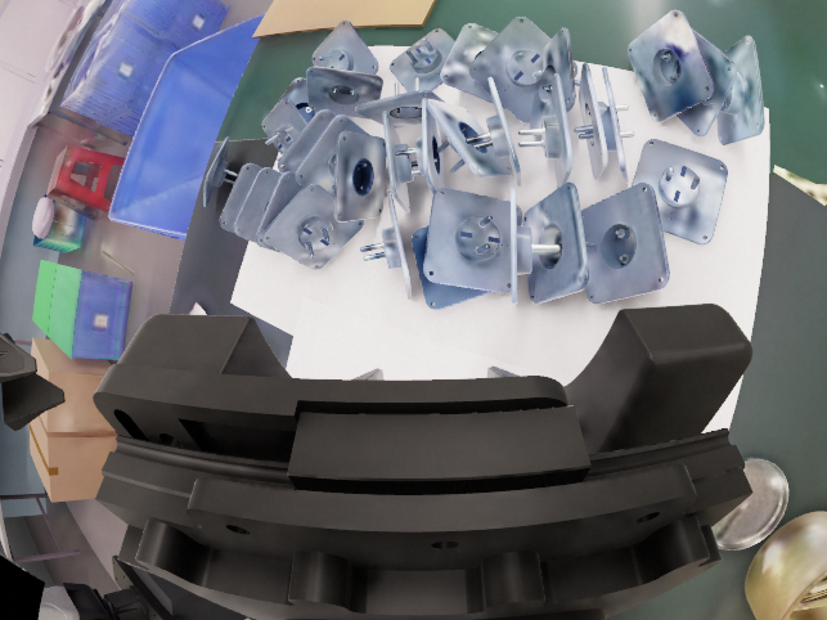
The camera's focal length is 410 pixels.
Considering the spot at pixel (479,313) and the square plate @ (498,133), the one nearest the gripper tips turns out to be the spot at pixel (479,313).
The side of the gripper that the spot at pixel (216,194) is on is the left.
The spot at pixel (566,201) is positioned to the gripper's right.
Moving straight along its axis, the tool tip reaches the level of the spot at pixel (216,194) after 31 cm.
